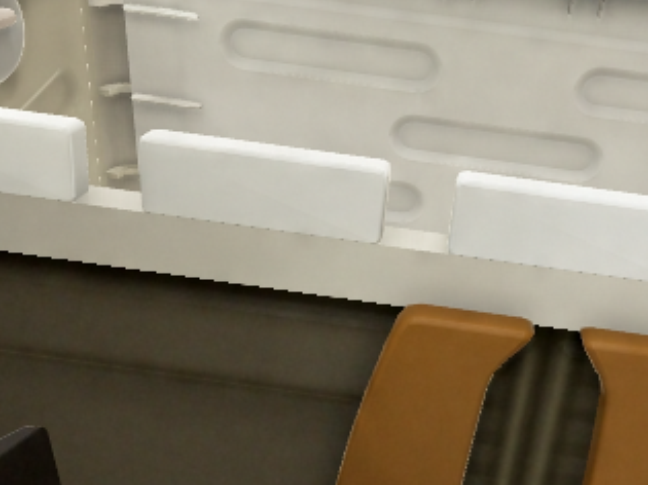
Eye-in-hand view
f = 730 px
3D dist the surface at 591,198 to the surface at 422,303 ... 0.045 meters
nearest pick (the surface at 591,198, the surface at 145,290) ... the surface at 591,198
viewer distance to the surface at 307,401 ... 0.191 meters
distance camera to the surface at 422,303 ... 0.171 meters
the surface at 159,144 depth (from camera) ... 0.168 meters
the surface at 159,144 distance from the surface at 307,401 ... 0.074 meters
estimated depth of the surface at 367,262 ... 0.170 meters
